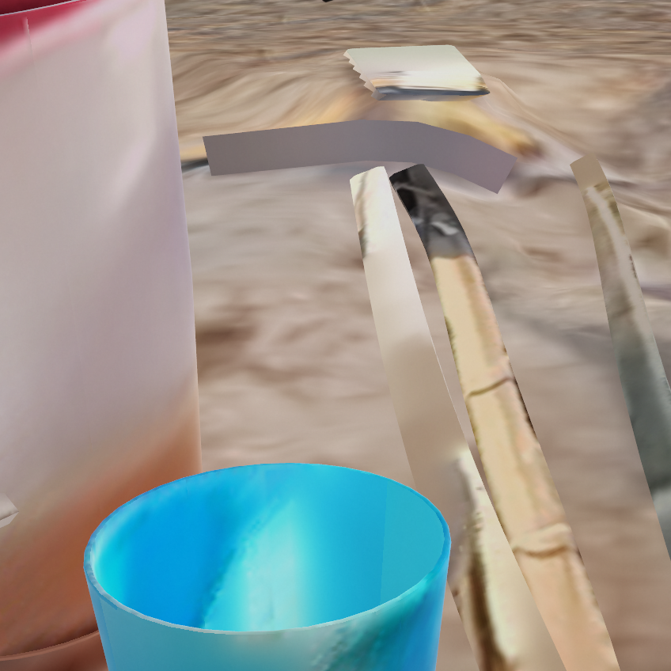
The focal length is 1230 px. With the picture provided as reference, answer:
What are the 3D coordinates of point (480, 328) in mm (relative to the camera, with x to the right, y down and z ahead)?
(64, -3, 542)

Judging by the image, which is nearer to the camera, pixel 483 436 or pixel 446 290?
pixel 483 436

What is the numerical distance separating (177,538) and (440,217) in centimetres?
40.5

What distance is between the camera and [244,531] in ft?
0.957

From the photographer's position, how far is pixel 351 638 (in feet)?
0.738

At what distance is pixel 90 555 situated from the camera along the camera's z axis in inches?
9.86

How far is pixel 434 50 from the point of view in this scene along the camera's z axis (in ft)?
3.288

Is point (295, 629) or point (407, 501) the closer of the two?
point (295, 629)

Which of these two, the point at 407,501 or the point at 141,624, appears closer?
the point at 141,624

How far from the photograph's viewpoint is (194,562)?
0.288 metres

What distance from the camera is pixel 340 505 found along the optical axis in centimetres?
28.8

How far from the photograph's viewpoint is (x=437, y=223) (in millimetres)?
658

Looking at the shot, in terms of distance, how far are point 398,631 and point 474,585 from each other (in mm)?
148

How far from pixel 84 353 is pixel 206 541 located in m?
0.084

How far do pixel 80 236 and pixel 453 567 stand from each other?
0.153m

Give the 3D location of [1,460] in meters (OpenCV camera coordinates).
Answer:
(-0.095, 0.035, 0.350)

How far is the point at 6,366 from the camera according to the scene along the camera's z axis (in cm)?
33.8
